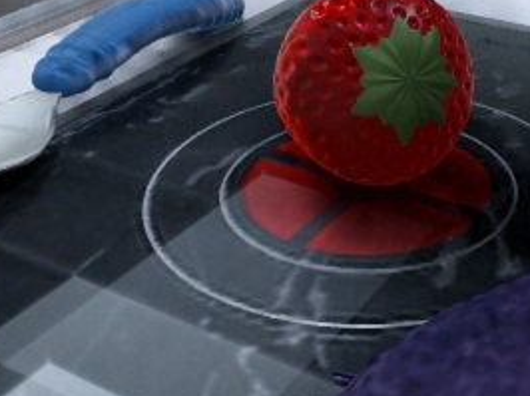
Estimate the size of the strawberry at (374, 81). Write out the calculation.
True size ≈ 3.8 cm
Opposite edges: (304, 11), (447, 153)
Size in the image = sqrt((447 - 304)^2 + (153 - 11)^2) = 202 px
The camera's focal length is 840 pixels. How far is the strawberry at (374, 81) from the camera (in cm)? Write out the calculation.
Distance = focal length * true size / size in the image = 840 * 3.8 / 202 = 15.8 cm
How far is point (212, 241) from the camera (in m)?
0.157
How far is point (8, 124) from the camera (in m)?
0.189
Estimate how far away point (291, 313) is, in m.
0.140
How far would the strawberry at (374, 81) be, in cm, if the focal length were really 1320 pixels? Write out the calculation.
Distance = focal length * true size / size in the image = 1320 * 3.8 / 202 = 24.8 cm
